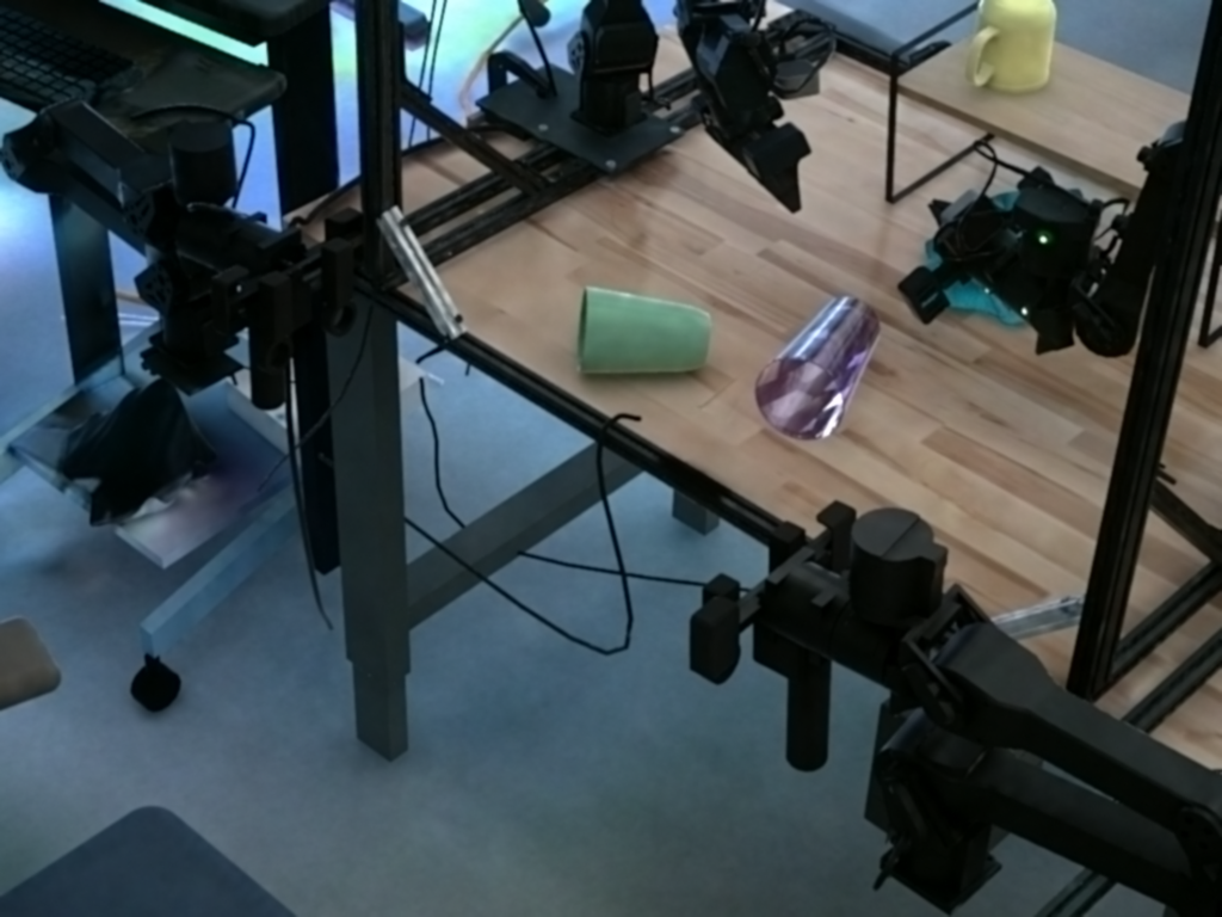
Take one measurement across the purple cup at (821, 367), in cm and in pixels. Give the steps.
Physical span ≈ 8.1 cm
Edge pixels: (793, 338), (851, 397)
Span in pixels = √((851 − 793)² + (397 − 338)²) = 83 px
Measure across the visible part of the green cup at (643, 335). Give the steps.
Physical span ≈ 7.2 cm
Edge pixels: (643, 297), (643, 371)
Span in pixels = 371 − 297 = 74 px
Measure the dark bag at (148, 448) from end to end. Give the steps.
Physical span ≈ 17.7 cm
Edge pixels: (83, 488), (193, 421)
Span in pixels = √((193 − 83)² + (488 − 421)²) = 129 px
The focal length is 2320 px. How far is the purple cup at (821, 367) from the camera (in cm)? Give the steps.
Depth = focal length × physical span ÷ span in pixels = 2320 × 8.1 ÷ 83 = 226.4 cm
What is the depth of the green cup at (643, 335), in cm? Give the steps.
Depth = focal length × physical span ÷ span in pixels = 2320 × 7.2 ÷ 74 = 225.7 cm
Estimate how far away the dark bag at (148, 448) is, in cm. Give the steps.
Depth = focal length × physical span ÷ span in pixels = 2320 × 17.7 ÷ 129 = 318.3 cm
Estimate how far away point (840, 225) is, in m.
2.51
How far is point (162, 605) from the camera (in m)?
3.01
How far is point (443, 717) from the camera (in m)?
3.04
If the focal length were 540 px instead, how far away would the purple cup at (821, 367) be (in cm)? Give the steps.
Depth = focal length × physical span ÷ span in pixels = 540 × 8.1 ÷ 83 = 52.7 cm
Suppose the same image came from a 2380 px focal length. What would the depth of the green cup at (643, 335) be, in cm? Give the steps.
Depth = focal length × physical span ÷ span in pixels = 2380 × 7.2 ÷ 74 = 231.6 cm
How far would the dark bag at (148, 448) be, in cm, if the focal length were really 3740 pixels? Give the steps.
Depth = focal length × physical span ÷ span in pixels = 3740 × 17.7 ÷ 129 = 513.2 cm
